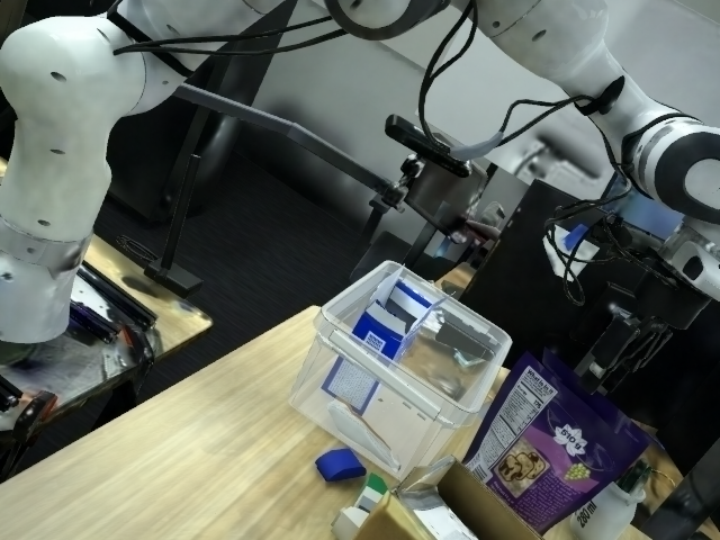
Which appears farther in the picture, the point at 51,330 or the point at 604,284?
the point at 604,284

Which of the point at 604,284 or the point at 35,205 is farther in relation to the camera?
the point at 604,284

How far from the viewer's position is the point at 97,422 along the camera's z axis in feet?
3.717

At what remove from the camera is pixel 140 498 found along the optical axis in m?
0.786

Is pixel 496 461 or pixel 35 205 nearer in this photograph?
pixel 35 205

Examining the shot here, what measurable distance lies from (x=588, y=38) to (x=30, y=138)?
1.892ft

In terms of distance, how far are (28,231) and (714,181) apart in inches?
29.32

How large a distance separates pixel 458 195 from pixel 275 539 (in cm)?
180.1

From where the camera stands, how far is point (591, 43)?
2.488ft

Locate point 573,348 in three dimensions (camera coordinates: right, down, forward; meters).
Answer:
(0.393, 0.144, 1.421)

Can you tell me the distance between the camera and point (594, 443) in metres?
0.950

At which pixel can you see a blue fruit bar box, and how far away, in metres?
[395, 298], 1.210 metres

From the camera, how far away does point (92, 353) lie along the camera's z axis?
102.6 centimetres

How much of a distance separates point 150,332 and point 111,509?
1.321 feet

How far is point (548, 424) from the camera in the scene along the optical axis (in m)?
0.975

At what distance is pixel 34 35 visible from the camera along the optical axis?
727mm

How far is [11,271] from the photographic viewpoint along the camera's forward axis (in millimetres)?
883

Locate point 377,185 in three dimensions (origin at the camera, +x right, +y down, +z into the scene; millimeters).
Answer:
(31, -152, 1378)
